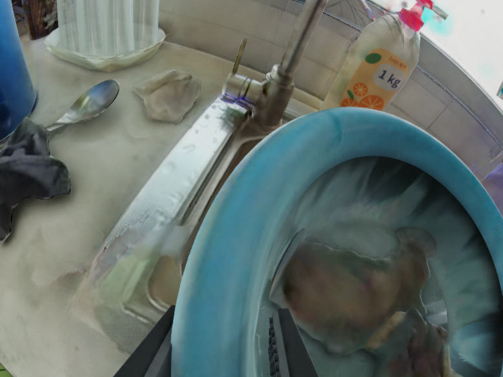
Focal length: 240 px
Lateral offset, tool tip to the tall blue jug @ column 11, row 99? A rough figure will do. Left: 13 inches.
Along the line the hand is pointing, how far ahead of the fingertips does the clear glass @ column 118, row 9 lie? A rough figure will do. 7 inches.
how much do i slide the jaws over and up or down so they're lined up on the black cloth @ column 31, row 158
A rough figure will do. Left: 9 inches / up: 3 inches.
Is the clear glass @ column 118, row 9 left or right of the gripper, and by how much? A rough figure will do. Left: 8 inches.
Please give the three-axis offset from the jaws to the dish soap bottle @ column 394, row 42. A rough figure will do. Right: 8 inches / up: 10 inches / forward: 7 inches.
How far is the black cloth @ column 31, row 158 from where the picture was taken? A rough figure will do. 7 inches.
What's the image-vertical offset of the clear glass @ column 118, row 9 from the gripper's line in the wrist camera? A rough figure will do. Up: 13 inches.
The tall blue jug @ column 11, row 99 — how far ahead of the fingertips along the approach axis? A rough figure will do. 5 inches.
